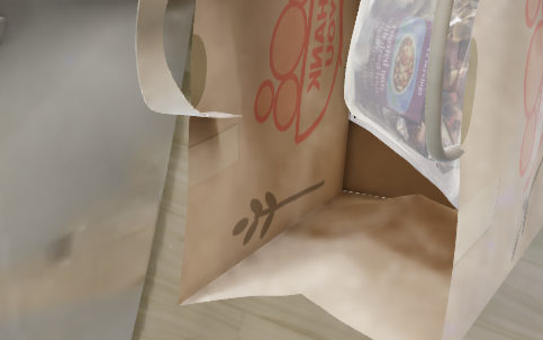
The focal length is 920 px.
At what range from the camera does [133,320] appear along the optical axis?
1.663m

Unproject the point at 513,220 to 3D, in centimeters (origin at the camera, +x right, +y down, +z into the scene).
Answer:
(15.1, 3.1, 57.6)

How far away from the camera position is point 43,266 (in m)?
1.322

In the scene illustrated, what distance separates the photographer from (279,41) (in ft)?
1.968

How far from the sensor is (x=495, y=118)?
0.473 m

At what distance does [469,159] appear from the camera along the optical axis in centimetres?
42.5

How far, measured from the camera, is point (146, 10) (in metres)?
0.411

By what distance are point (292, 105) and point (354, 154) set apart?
16.7 cm

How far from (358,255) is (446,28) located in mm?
221

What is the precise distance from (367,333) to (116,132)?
1.001 metres

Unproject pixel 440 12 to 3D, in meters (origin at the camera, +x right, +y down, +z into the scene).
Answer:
(0.062, -0.058, 0.343)

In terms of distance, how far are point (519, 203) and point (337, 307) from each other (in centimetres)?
18.8

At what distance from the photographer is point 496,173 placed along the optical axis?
19.09 inches

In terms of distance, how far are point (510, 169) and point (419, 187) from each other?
261 millimetres

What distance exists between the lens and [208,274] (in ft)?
1.758

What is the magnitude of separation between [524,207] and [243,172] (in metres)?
0.203

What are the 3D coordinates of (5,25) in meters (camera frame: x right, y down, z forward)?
(-0.314, -0.170, 1.098)

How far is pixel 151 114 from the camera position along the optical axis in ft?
4.869
